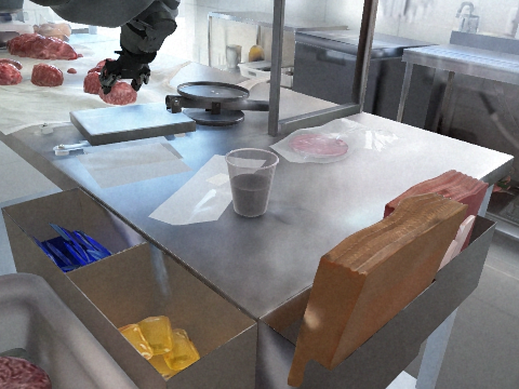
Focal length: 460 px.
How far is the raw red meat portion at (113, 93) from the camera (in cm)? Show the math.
Physical size: about 8.5 cm
Edge pixels: (98, 93), (137, 93)
Size in the image = 137 - 98 = 39 px
Depth = focal length * physical size / size in the image = 460 * 8.5 / 39 = 100.3 cm
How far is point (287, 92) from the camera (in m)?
1.315
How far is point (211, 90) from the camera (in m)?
1.026
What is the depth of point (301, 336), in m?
0.417
